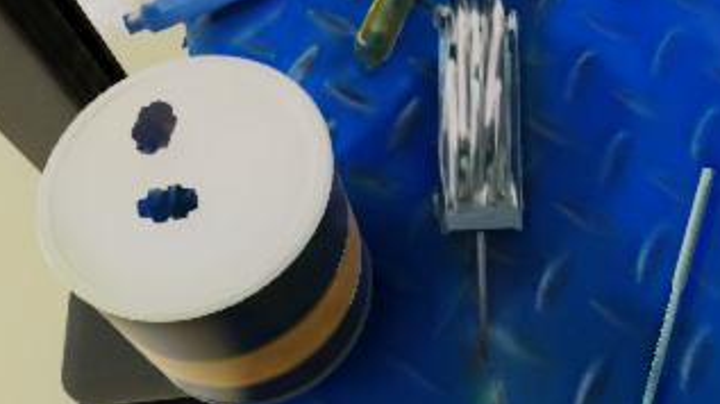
- Estimate the distance from the camera to the yellow screwdriver at (382, 10).
- 429 millimetres
- From the camera's point of view, which is nearer: the surface at (28, 98) or the surface at (312, 355)?
- the surface at (312, 355)
- Estimate the distance from the camera to the surface at (287, 139).
- 315 millimetres
- What's the distance from my viewpoint to the surface at (178, 266)?
- 298 millimetres
- Estimate the distance from the camera to the surface at (228, 362).
- 330 millimetres
- The surface at (126, 234) from the yellow screwdriver at (382, 10), distance?
- 182 millimetres
- What's the depth of the surface at (280, 259) in this frame?
- 291 millimetres
- How far is the surface at (126, 234) from where the picture was taken?
- 307 millimetres
